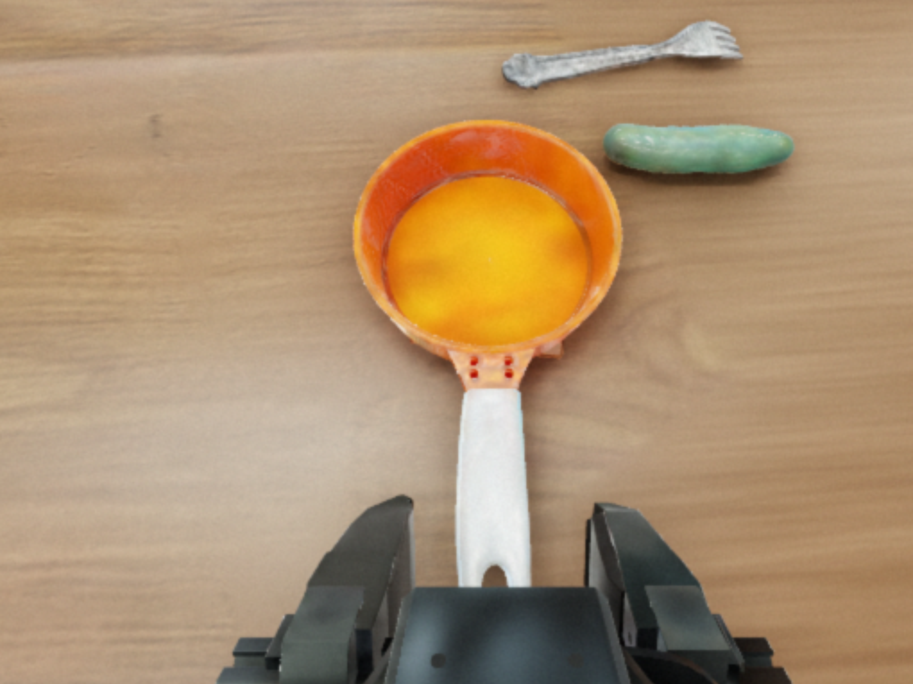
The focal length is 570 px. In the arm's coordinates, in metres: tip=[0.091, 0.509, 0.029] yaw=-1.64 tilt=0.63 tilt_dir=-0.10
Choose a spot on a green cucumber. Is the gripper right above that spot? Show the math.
Green cucumber: at (691, 153)
Spot straight below the gripper: (499, 539)
Error right in the picture ≈ 0.077 m
Error up in the picture ≈ 0.140 m
Picture right, in the arm's axes = (cos(yaw), sin(yaw)) = (cos(-1.64), sin(-1.64)) = (-0.069, -0.998)
Picture up, in the arm's axes = (-sin(yaw), cos(yaw)) = (0.998, -0.069)
Move = error right × picture right + error up × picture up = 0.077 × (-0.069, -0.998) + 0.140 × (0.998, -0.069) = (0.134, -0.087) m
New position = tip + move = (0.091, 0.509) + (0.134, -0.087) = (0.225, 0.422) m
Distance to move = √(0.134² + (-0.087)²) = 0.160 m
Lined up (within 0.02 m)? 0.160 ≥ 0.02, so no
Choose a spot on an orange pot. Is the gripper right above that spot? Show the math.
Orange pot: at (487, 280)
Spot straight below the gripper: (499, 539)
Error right in the picture ≈ -0.002 m
Error up in the picture ≈ 0.090 m
Picture right, in the arm's axes = (cos(yaw), sin(yaw)) = (cos(-1.64), sin(-1.64)) = (-0.069, -0.998)
Picture up, in the arm's axes = (-sin(yaw), cos(yaw)) = (0.998, -0.069)
Move = error right × picture right + error up × picture up = -0.002 × (-0.069, -0.998) + 0.090 × (0.998, -0.069) = (0.090, -0.004) m
New position = tip + move = (0.091, 0.509) + (0.090, -0.004) = (0.181, 0.505) m
Distance to move = √(0.090² + (-0.004)²) = 0.090 m
Lined up (within 0.02 m)? 0.090 ≥ 0.02, so no
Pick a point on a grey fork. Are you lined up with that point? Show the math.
Grey fork: at (708, 40)
Spot straight below the gripper: (499, 539)
Error right in the picture ≈ 0.097 m
Error up in the picture ≈ 0.210 m
Picture right, in the arm's axes = (cos(yaw), sin(yaw)) = (cos(-1.64), sin(-1.64)) = (-0.069, -0.998)
Picture up, in the arm's axes = (-sin(yaw), cos(yaw)) = (0.998, -0.069)
Move = error right × picture right + error up × picture up = 0.097 × (-0.069, -0.998) + 0.210 × (0.998, -0.069) = (0.203, -0.111) m
New position = tip + move = (0.091, 0.509) + (0.203, -0.111) = (0.294, 0.398) m
Distance to move = √(0.203² + (-0.111)²) = 0.231 m
Lined up (within 0.02 m)? 0.231 ≥ 0.02, so no
